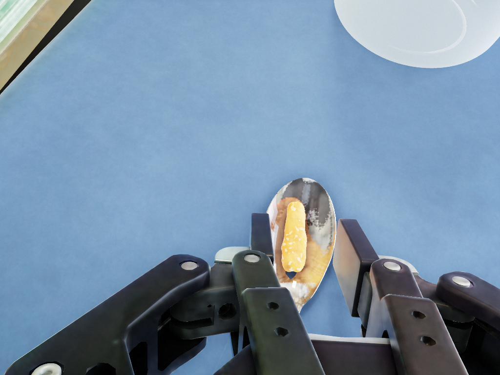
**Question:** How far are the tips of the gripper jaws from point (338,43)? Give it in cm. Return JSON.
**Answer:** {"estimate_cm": 14.3}

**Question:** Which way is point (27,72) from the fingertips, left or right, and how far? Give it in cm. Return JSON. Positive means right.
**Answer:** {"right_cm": -14.7}

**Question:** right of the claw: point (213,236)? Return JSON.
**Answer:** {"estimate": false}

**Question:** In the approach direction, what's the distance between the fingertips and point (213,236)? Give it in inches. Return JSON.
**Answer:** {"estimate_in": 0.8}

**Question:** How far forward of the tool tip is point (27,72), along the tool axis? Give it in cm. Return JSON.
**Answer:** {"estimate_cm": 8.4}

